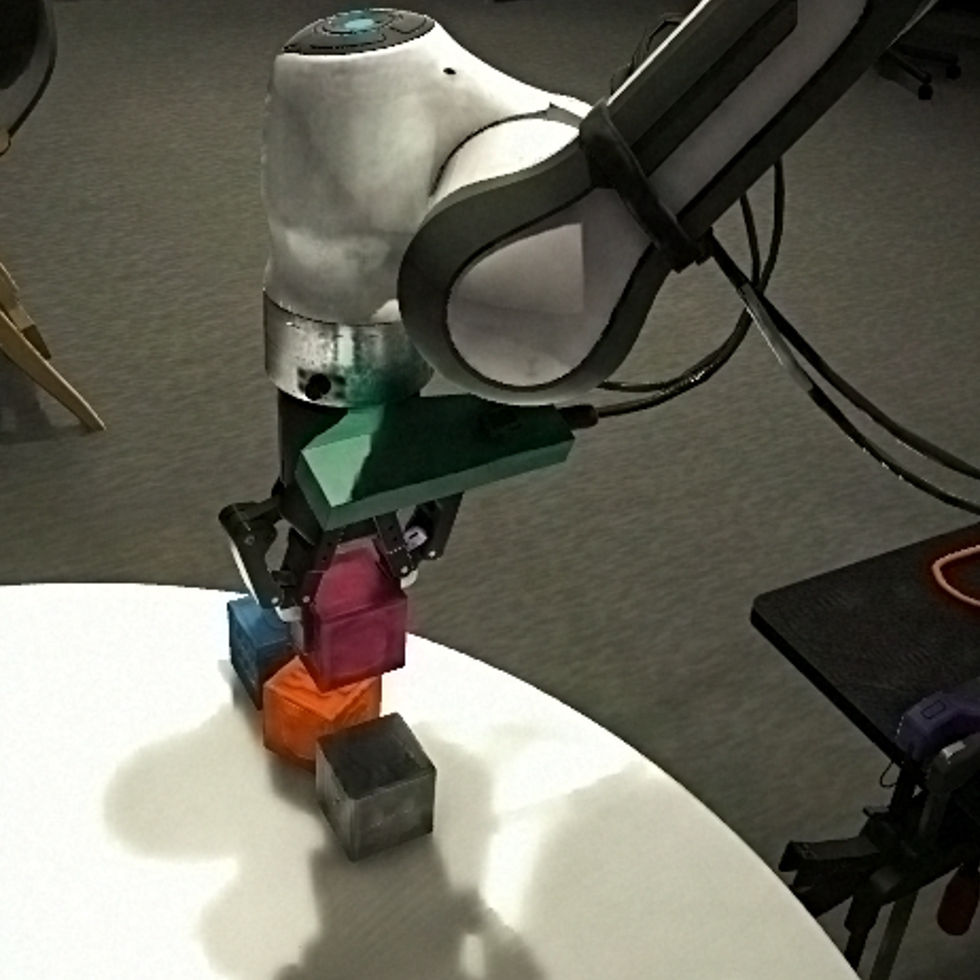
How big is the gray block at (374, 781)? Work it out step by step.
True size ≈ 7.4 cm
Edge pixels: (353, 725), (399, 843)
Size in the image = sqrt((399 - 353)^2 + (843 - 725)^2) = 127 px
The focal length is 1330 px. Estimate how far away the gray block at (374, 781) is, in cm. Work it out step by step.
Distance from the camera = focal length * true size / size in the image = 1330 * 7.4 / 127 = 77.5 cm
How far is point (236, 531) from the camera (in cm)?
68.9
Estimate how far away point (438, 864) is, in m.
0.78
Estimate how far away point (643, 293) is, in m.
0.53
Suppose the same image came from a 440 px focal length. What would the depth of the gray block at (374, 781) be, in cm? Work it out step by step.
Distance from the camera = focal length * true size / size in the image = 440 * 7.4 / 127 = 25.6 cm
